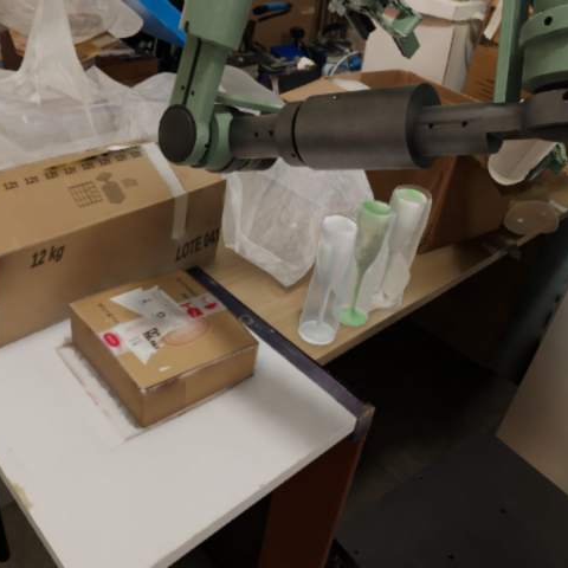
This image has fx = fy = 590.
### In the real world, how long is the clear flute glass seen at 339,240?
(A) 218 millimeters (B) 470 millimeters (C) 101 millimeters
A

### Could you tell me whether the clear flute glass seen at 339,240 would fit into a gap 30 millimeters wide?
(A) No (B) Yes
A

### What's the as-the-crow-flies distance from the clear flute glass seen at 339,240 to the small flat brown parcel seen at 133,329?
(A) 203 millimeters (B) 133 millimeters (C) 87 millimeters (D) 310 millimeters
D

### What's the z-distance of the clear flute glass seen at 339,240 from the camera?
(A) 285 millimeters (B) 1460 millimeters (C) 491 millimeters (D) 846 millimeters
D

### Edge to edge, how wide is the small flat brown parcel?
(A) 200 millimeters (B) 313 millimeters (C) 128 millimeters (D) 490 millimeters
A

